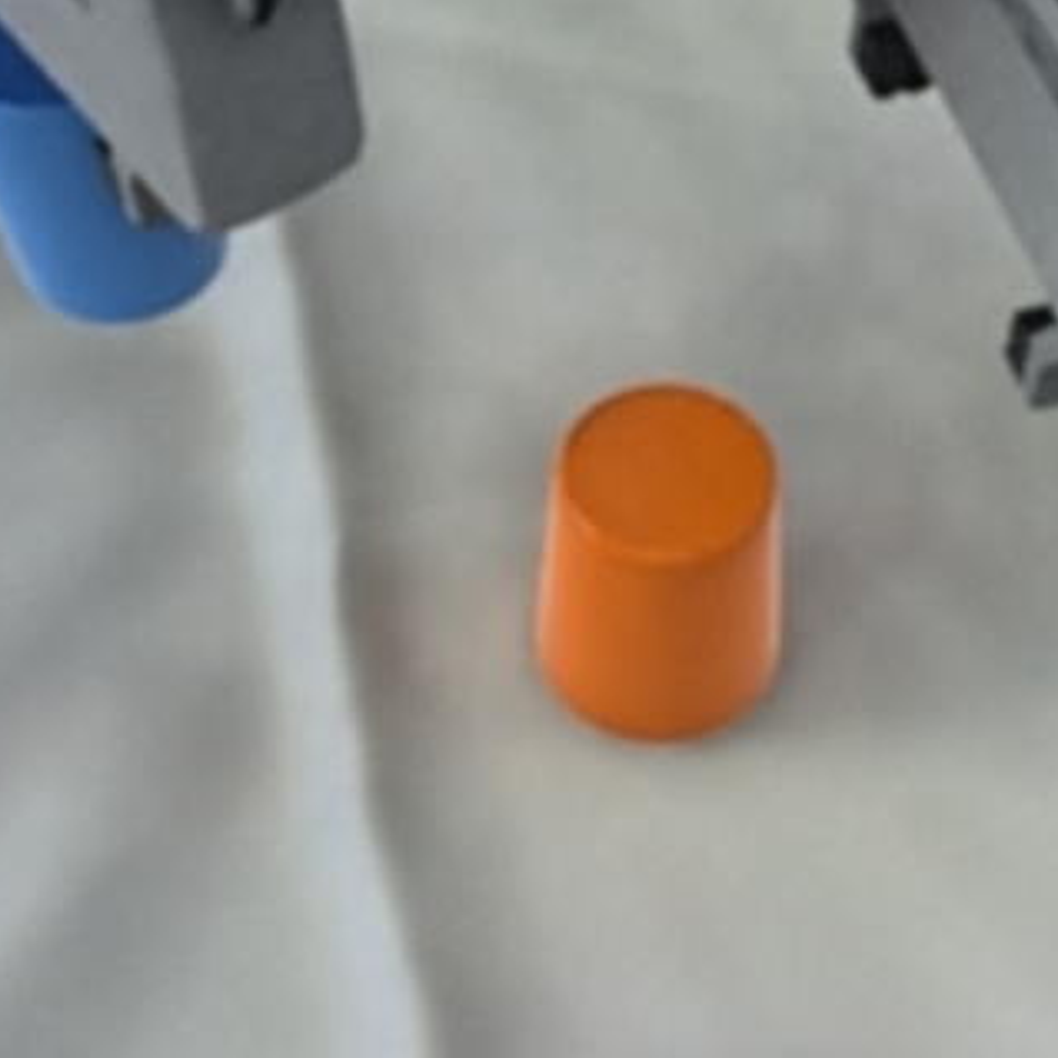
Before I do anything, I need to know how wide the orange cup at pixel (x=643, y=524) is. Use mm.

Somewhere near 56 mm.

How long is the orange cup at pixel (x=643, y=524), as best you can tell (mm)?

It comes to about 95 mm.

